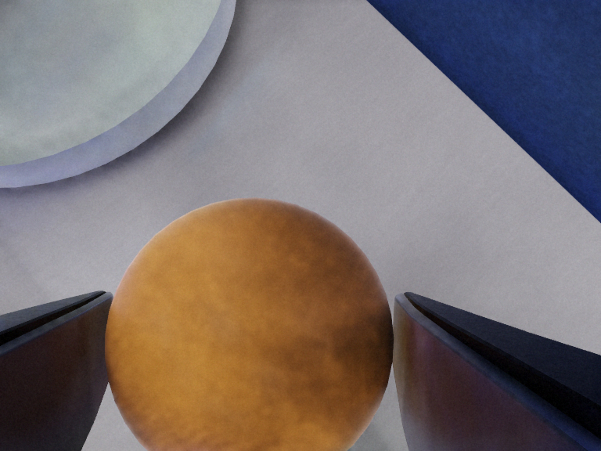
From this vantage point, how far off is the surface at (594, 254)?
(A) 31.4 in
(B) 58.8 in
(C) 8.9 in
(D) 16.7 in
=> (C) 8.9 in
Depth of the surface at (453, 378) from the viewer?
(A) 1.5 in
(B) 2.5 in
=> (B) 2.5 in
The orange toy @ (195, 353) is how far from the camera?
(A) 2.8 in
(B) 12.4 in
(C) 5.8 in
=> (A) 2.8 in
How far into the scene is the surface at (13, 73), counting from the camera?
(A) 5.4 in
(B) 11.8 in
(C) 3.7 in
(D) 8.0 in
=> (D) 8.0 in
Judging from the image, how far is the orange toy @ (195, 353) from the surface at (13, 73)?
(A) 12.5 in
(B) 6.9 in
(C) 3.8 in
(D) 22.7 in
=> (B) 6.9 in
